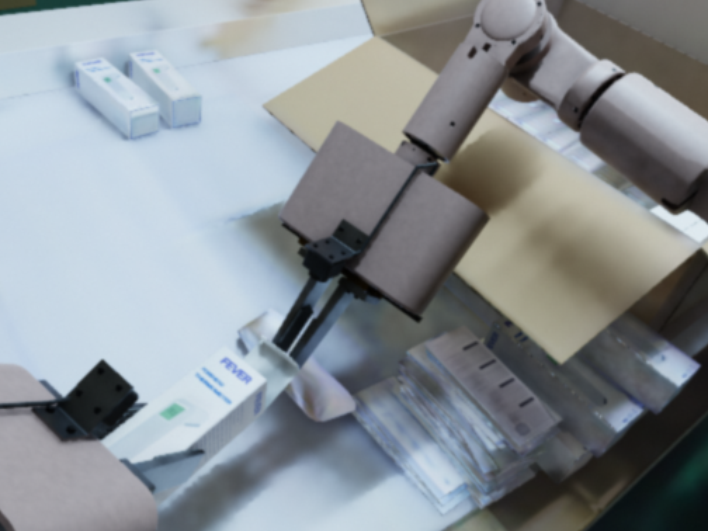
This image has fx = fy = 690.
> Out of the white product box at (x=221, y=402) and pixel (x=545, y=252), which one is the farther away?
pixel (x=545, y=252)
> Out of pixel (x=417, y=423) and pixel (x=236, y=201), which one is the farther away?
pixel (x=236, y=201)
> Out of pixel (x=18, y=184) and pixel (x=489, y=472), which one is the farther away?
pixel (x=18, y=184)
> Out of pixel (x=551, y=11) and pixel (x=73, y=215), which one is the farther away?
pixel (x=551, y=11)
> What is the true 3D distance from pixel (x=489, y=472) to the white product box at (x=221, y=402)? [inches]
10.8 inches
